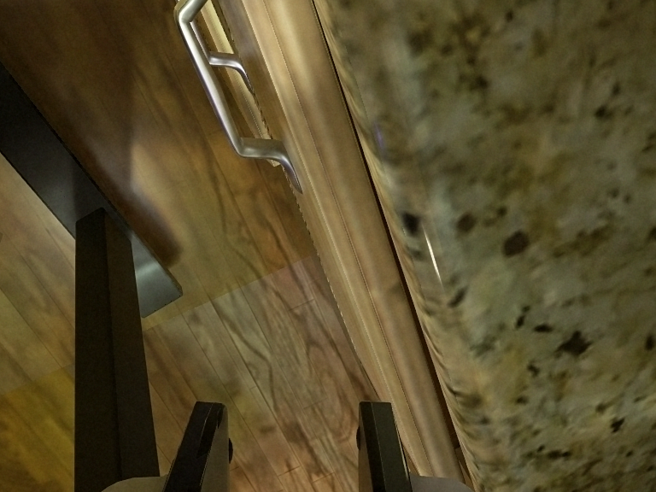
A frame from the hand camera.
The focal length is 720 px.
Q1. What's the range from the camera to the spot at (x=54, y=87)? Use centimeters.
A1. 102.2 cm.

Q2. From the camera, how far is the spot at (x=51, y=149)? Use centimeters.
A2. 98.9 cm.

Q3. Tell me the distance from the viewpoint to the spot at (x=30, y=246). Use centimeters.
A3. 113.2 cm.

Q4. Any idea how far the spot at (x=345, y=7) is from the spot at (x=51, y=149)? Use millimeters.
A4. 903 mm.

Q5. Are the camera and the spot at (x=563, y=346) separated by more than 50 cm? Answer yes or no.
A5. No.

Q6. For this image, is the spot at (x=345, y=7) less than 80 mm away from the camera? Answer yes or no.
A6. No.

